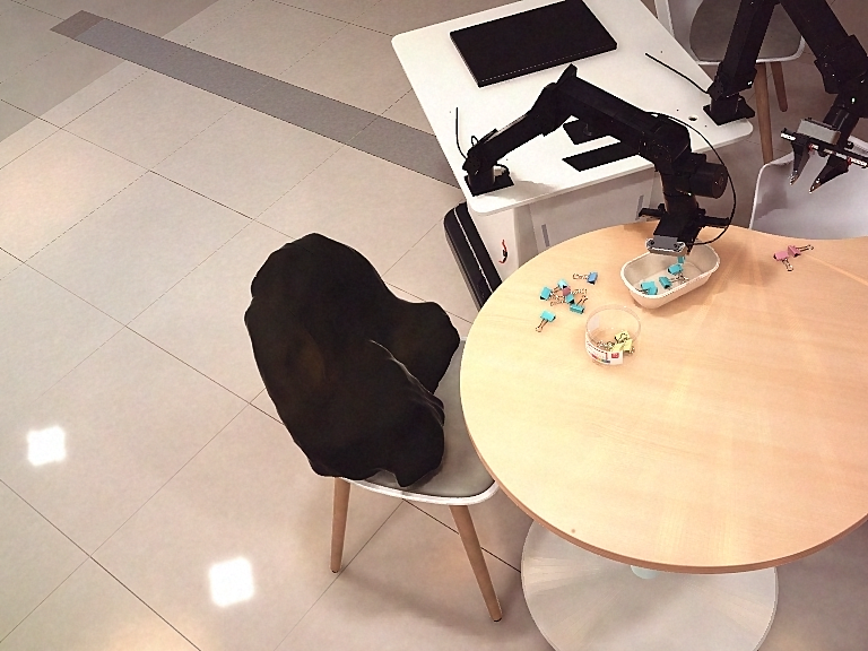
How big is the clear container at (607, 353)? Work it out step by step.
Real size ≈ 11.9 cm
Edge pixels: (613, 304), (613, 367)
Size in pixels = 367 - 304 = 63 px
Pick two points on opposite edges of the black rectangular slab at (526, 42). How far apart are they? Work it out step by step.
Real size ≈ 38.2 cm
Edge pixels: (463, 60), (600, 22)
Size in pixels = sqrt((600 - 463)^2 + (60 - 22)^2) = 142 px
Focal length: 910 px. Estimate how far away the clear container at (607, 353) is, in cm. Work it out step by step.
Distance = focal length * real size / size in pixels = 910 * 11.9 / 63 = 171.9 cm
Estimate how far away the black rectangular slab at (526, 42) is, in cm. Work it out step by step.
Distance = focal length * real size / size in pixels = 910 * 38.2 / 142 = 244.8 cm
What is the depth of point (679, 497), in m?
1.484
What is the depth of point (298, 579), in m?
2.336
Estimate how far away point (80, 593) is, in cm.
239.4
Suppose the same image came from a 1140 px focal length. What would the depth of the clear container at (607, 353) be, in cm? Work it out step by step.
Distance = focal length * real size / size in pixels = 1140 * 11.9 / 63 = 215.3 cm
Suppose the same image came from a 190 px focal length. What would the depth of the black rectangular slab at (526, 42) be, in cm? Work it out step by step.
Distance = focal length * real size / size in pixels = 190 * 38.2 / 142 = 51.1 cm
